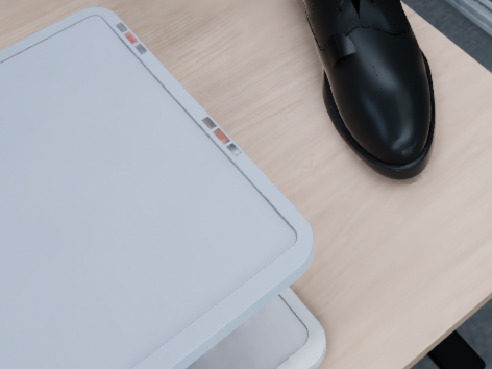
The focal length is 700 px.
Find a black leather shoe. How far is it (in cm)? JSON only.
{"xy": [372, 96], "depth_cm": 60.3}
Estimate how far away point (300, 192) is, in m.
0.604
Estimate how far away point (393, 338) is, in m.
0.524
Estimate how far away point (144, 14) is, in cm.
74.5
